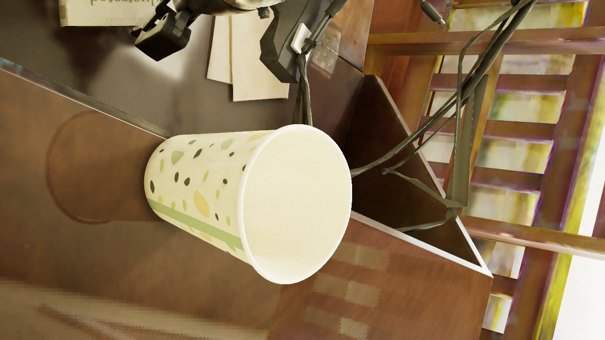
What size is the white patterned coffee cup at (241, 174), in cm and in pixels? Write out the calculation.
Actual span ≈ 12.3 cm
Edges: (175, 136), (344, 234)
Apparent span = sqrt((344 - 175)^2 + (234 - 136)^2) = 195 px
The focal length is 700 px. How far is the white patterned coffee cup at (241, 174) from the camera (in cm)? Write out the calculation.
Distance = focal length * actual span / apparent span = 700 * 12.3 / 195 = 44.2 cm
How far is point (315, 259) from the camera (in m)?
0.410
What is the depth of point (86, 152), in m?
0.413
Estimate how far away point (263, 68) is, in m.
0.832
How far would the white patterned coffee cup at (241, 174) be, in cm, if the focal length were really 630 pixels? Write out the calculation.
Distance = focal length * actual span / apparent span = 630 * 12.3 / 195 = 39.7 cm
